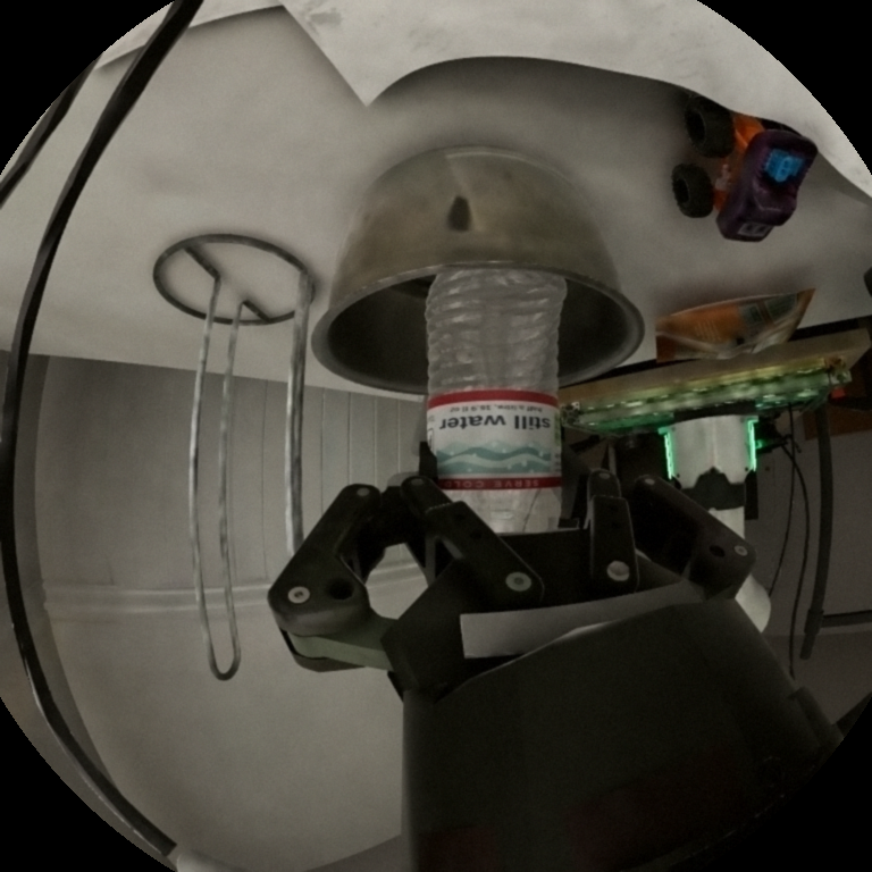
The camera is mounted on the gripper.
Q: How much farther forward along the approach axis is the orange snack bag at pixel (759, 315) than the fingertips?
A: 3.5 centimetres forward.
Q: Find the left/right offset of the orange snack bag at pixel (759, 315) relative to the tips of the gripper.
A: That's 22.2 centimetres to the right.
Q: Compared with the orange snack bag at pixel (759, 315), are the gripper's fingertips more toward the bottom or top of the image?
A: The gripper's fingertips are nearer the bottom of the image than the orange snack bag at pixel (759, 315).
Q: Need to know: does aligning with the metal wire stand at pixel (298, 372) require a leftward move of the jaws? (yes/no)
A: Yes.
